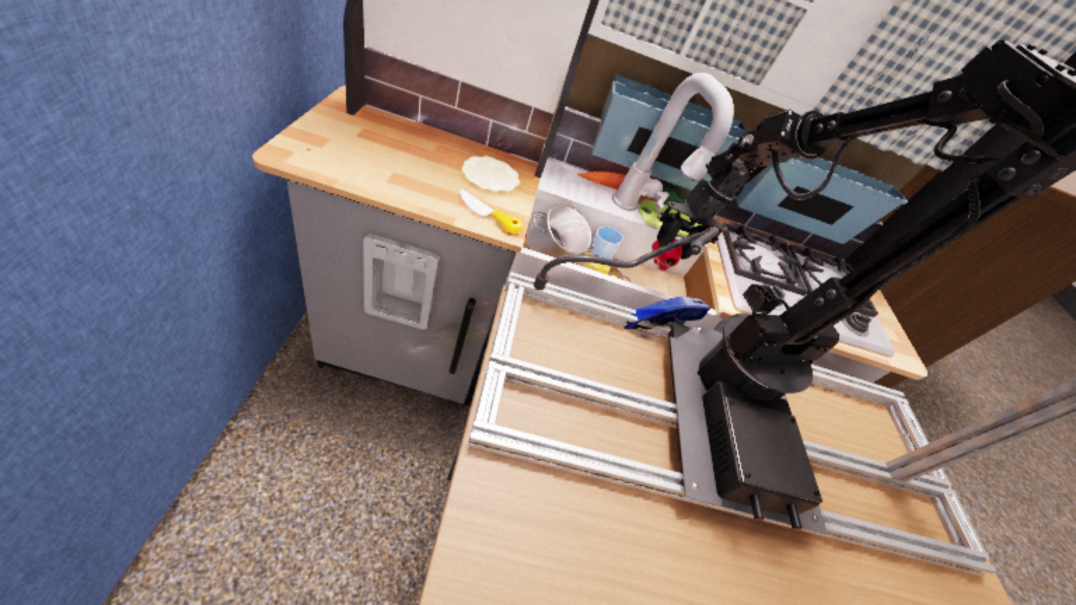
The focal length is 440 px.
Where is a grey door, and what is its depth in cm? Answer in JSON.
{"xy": [398, 310], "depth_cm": 79.4}
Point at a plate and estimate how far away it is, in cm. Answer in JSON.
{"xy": [496, 170], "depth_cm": 74.3}
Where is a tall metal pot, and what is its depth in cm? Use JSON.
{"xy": [565, 235], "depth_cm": 79.7}
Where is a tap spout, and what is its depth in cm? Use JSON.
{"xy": [712, 146], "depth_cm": 59.7}
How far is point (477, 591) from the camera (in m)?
0.349
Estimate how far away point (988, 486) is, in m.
1.355
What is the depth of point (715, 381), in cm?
50.8
